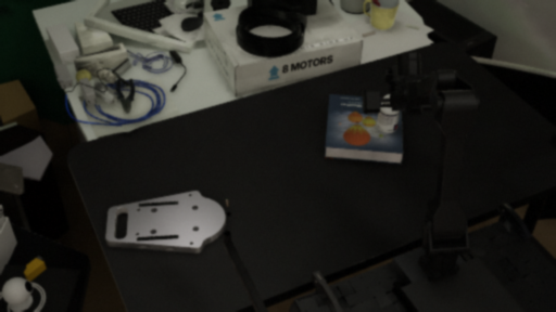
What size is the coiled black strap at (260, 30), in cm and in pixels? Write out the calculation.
True span ≈ 22.2 cm
Endpoints: (235, 30), (305, 30)
Span in the image = 305 - 235 = 70 px
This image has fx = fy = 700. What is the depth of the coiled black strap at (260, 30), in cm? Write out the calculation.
Distance from the camera = focal length * true span / span in the image = 700 * 22.2 / 70 = 222.0 cm
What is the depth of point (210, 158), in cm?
190.5
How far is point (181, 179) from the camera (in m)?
1.844
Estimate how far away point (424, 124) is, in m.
2.030
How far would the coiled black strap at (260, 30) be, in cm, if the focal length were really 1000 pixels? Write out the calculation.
Distance from the camera = focal length * true span / span in the image = 1000 * 22.2 / 70 = 317.1 cm
